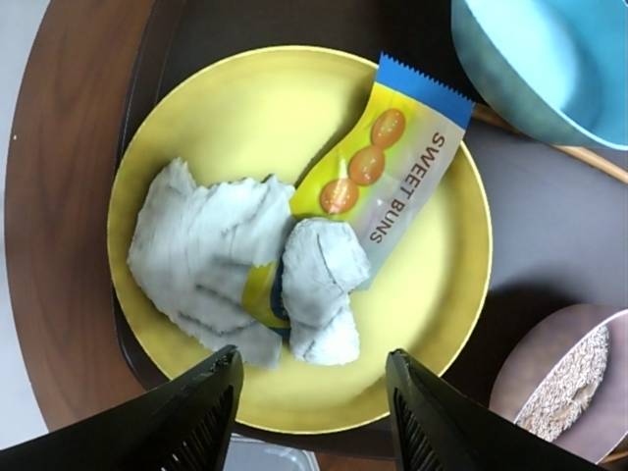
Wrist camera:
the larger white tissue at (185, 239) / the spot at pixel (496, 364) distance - 17.8 centimeters.
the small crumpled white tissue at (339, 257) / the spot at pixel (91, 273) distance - 17.7 centimeters.
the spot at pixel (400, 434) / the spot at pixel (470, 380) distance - 10.0 centimeters.
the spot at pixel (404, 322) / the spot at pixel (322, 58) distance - 12.7 centimeters.
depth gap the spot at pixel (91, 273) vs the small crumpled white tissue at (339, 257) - 5.3 centimeters.
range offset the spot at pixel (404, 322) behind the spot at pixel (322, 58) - 2.5 centimeters.
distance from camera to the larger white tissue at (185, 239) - 13.3 centimeters.
